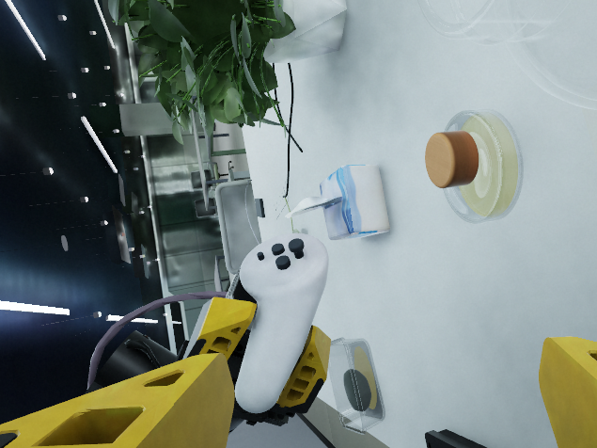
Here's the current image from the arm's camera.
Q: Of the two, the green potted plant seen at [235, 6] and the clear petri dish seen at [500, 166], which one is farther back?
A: the green potted plant
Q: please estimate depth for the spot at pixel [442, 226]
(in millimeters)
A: 501 mm
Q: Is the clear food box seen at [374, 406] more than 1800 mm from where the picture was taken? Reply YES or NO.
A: NO
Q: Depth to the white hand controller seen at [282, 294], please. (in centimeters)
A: 32.0 cm
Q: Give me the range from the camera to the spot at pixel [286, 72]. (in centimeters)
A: 113.5 cm
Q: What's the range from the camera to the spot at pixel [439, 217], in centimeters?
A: 50.4 cm
